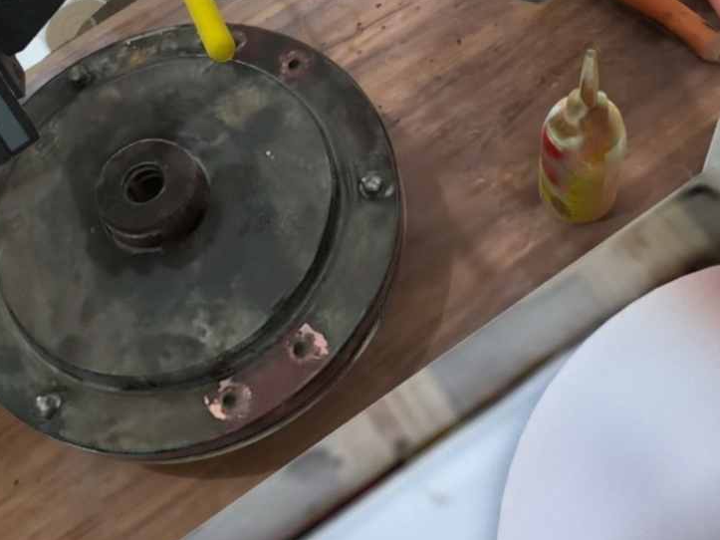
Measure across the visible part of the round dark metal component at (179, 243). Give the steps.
Actual size ≈ 21.0 cm
Edge pixels: (41, 433), (320, 52)
Size in the image = √((320 - 41)² + (433 - 52)²) = 472 px
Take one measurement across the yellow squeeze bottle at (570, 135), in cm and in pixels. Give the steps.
Actual size ≈ 3.7 cm
Edge pixels: (540, 134), (626, 137)
Size in the image = √((626 - 540)² + (137 - 134)²) = 86 px
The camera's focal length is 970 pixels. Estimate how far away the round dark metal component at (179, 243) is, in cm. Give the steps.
Distance from the camera = focal length × actual size / size in the image = 970 × 21.0 / 472 = 43.2 cm
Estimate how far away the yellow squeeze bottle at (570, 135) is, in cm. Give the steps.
Distance from the camera = focal length × actual size / size in the image = 970 × 3.7 / 86 = 41.7 cm
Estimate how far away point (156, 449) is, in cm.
39.0
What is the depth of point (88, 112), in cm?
45.9
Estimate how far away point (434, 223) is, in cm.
49.0
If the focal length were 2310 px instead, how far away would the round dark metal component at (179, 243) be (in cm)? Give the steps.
Distance from the camera = focal length × actual size / size in the image = 2310 × 21.0 / 472 = 102.8 cm
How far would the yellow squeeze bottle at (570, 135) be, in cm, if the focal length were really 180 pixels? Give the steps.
Distance from the camera = focal length × actual size / size in the image = 180 × 3.7 / 86 = 7.7 cm
